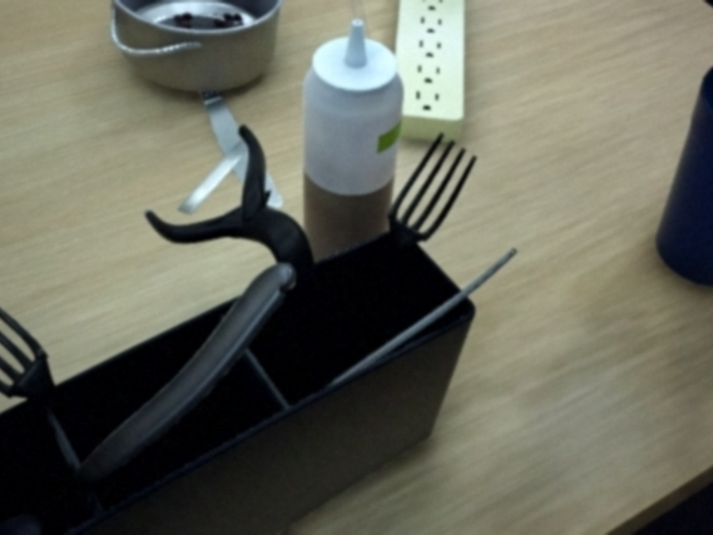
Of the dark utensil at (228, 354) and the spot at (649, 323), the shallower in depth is the dark utensil at (228, 354).
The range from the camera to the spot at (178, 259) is 0.514 m.
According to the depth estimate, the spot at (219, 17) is 0.666 m from the camera.
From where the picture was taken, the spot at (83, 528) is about 0.292 m away.
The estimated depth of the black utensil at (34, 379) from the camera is 0.315 m.
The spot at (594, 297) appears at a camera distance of 0.513 m.
